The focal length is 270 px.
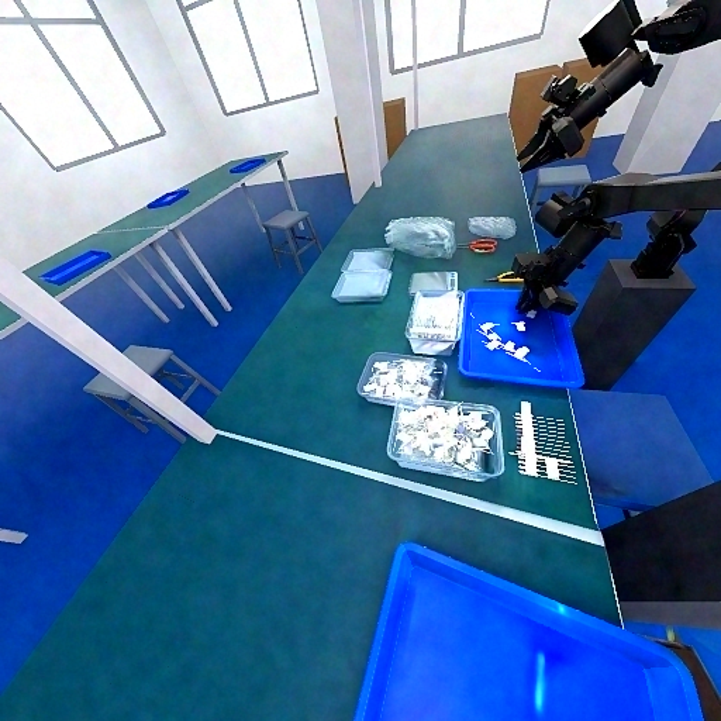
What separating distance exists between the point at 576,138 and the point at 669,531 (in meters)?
0.724

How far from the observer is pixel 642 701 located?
282 mm

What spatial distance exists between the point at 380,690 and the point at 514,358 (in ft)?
1.894

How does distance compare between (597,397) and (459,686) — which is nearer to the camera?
(459,686)

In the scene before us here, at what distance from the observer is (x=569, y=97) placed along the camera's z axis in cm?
49.3

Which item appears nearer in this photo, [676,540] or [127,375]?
[127,375]

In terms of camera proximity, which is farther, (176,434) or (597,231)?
(176,434)

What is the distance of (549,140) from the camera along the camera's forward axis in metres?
0.524

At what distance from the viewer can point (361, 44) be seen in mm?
1155

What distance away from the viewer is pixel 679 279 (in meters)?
0.667

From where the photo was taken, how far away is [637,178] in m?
0.402

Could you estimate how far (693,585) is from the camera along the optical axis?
1.384ft

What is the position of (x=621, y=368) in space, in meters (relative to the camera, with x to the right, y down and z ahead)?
(0.838, 0.025, 0.864)

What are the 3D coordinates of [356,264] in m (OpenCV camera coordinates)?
(-0.013, -0.345, 0.963)

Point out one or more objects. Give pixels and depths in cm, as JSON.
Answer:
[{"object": "clear bin", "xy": [427, 348], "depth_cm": 63.1}, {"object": "blue tray", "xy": [556, 368], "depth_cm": 56.0}, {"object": "clear plastic bag", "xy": [430, 241], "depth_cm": 84.8}]

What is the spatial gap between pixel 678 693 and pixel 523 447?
0.882 feet

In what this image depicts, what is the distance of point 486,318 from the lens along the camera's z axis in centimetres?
69.2

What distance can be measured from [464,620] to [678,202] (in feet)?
1.992
